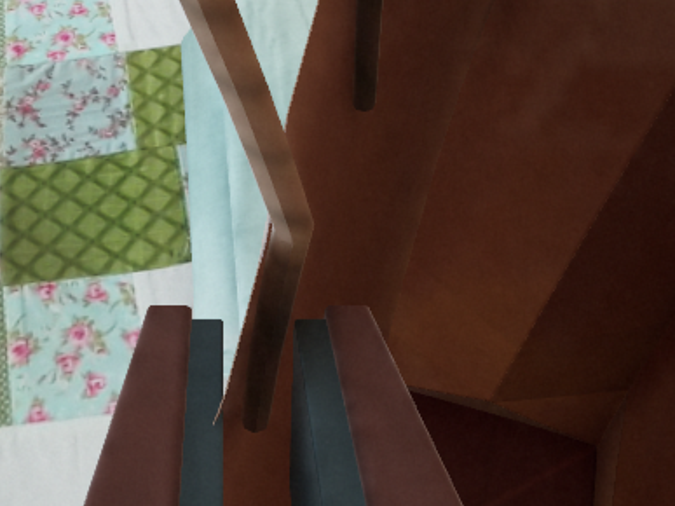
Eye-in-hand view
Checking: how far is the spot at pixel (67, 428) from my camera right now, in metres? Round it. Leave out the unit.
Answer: 0.49
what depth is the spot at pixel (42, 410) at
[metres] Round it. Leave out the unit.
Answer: 0.50
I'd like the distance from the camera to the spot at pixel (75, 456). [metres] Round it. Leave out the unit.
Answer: 0.49
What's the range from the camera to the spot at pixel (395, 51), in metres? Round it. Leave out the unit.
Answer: 0.17
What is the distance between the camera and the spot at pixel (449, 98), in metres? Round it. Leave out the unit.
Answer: 0.23
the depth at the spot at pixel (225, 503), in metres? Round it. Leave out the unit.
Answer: 0.13
